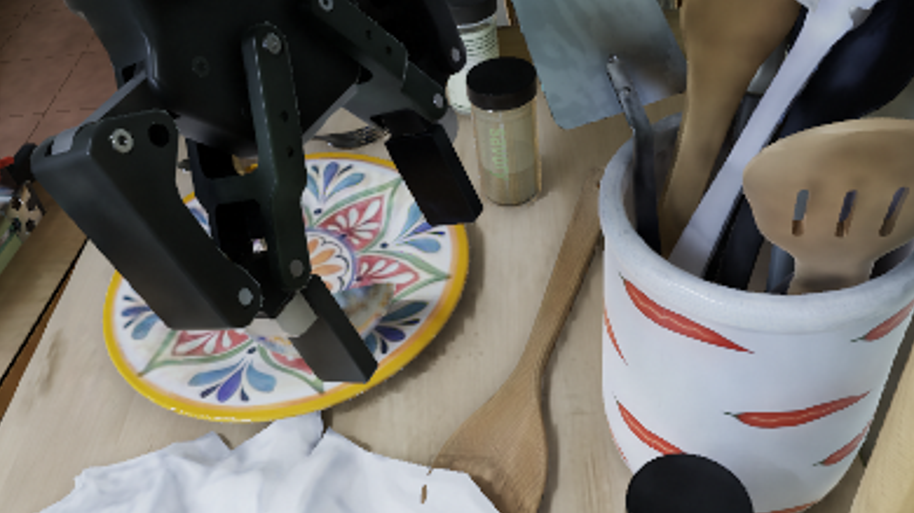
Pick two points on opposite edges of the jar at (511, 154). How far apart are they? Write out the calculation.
Actual span ≈ 4.6 cm
Edge pixels: (476, 157), (538, 152)
Span in pixels = sqrt((538 - 476)^2 + (157 - 152)^2) = 62 px
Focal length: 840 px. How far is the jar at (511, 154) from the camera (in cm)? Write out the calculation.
Depth = focal length * actual span / span in pixels = 840 * 4.6 / 62 = 62.3 cm
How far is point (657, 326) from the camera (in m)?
0.362
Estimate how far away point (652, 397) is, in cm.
39.8
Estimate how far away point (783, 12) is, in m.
0.380
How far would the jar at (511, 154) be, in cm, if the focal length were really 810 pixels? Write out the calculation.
Depth = focal length * actual span / span in pixels = 810 * 4.6 / 62 = 60.1 cm
